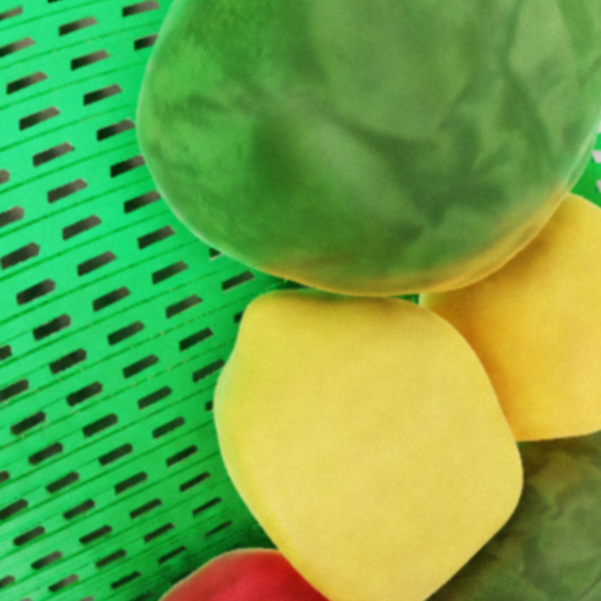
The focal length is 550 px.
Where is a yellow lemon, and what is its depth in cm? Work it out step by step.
Pixel: (396, 510)
Edges: (252, 514), (472, 350)
Size in the image = √((472 − 252)² + (514 − 350)²) = 274 px
True size ≈ 4.2 cm
Distance from the camera = focal length × true size / size in the image = 550 × 4.2 / 274 = 8.4 cm
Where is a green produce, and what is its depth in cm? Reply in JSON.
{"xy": [474, 38], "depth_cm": 5.0}
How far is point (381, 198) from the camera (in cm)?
5.8
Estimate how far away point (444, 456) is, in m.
0.085
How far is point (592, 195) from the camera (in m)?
0.110
